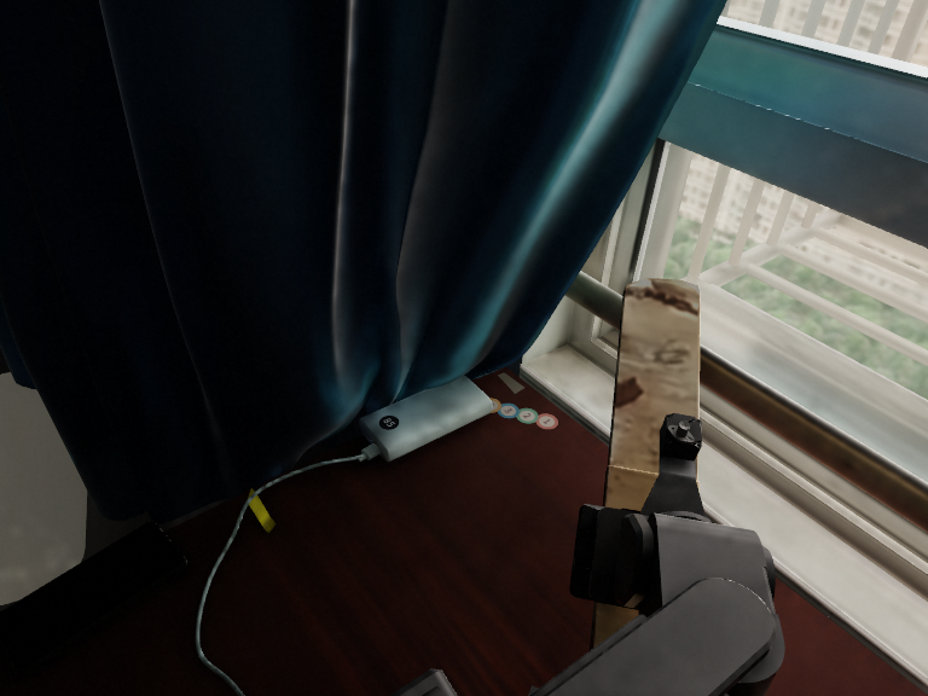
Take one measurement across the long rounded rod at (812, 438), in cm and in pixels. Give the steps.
True span ≈ 3.4 cm
Edge pixels: (804, 451), (825, 420)
Apparent span = sqrt((825 - 804)^2 + (451 - 420)^2) = 37 px
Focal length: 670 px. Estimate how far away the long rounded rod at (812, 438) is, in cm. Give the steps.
Depth = focal length * true span / apparent span = 670 * 3.4 / 37 = 61.6 cm
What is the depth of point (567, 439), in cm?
81.3
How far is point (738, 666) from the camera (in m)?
0.30
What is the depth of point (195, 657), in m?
0.59
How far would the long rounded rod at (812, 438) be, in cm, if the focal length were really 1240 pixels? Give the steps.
Depth = focal length * true span / apparent span = 1240 * 3.4 / 37 = 113.9 cm
